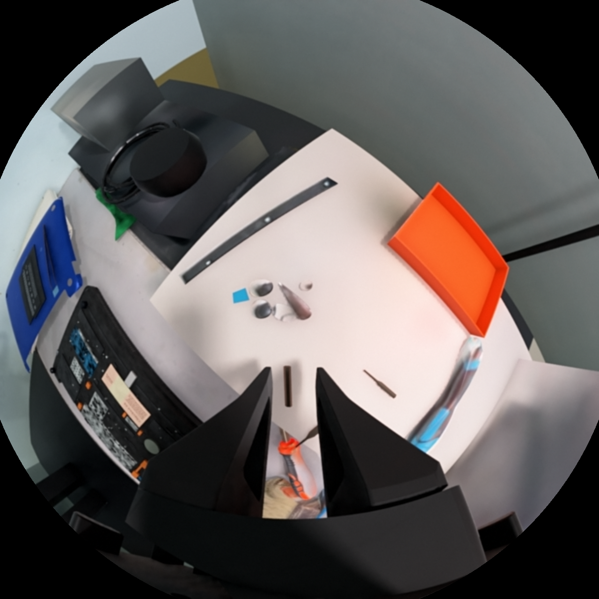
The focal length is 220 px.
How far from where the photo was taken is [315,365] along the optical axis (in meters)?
0.135

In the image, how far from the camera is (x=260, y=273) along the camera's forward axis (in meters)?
0.137

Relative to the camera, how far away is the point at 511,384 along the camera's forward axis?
134 mm

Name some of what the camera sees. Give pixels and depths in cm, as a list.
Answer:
- orange tray (477, 282): 14.1 cm
- black round gadget (159, 172): 12.1 cm
- grey box (143, 104): 14.0 cm
- blue bottom cover (57, 241): 16.5 cm

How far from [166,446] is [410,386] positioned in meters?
0.247

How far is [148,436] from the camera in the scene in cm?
17.4

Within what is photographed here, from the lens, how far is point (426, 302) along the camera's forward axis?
0.460 ft

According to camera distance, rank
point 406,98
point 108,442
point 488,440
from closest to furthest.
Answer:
point 488,440 → point 108,442 → point 406,98

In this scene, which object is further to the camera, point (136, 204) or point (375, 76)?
point (375, 76)

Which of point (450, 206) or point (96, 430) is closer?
point (450, 206)

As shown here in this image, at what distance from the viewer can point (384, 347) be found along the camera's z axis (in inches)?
5.40

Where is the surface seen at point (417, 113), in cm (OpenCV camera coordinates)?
(16.7, -26.2, 20.4)

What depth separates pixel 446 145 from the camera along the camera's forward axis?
0.716 feet

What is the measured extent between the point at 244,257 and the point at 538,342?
0.723m

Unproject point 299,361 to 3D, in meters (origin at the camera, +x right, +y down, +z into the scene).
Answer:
(0.000, 0.038, 0.134)

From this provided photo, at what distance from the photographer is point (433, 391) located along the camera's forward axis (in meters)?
0.137

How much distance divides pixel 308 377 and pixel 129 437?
0.239 metres

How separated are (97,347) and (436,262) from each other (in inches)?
13.50
